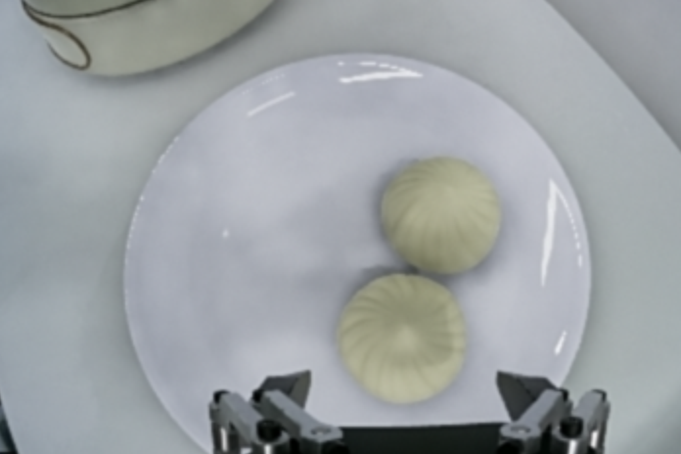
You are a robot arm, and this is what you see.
The width across the steamed baozi at column 423, row 222 works out to 75 millimetres.
Measured from the camera, the steamed baozi at column 423, row 222 is 290 millimetres away.
